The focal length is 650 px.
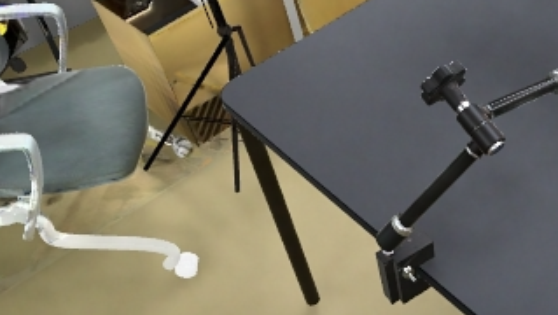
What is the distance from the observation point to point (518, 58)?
1.15 m

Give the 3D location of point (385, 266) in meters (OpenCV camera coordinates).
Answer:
(0.152, 0.150, 0.877)

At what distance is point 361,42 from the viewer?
1.29 meters

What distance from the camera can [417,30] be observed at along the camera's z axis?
50.34 inches

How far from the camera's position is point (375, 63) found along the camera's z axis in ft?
4.05

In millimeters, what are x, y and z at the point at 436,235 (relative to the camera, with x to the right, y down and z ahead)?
(237, 115, 925)

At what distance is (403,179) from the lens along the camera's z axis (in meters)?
1.01

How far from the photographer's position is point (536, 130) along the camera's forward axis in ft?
3.34

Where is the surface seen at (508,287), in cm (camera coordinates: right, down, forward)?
(31.5, 17.7, 83.6)

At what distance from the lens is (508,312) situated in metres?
0.81

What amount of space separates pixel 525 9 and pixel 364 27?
33.2cm

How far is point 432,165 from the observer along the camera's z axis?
1020mm

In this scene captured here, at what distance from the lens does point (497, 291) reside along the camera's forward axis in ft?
2.74
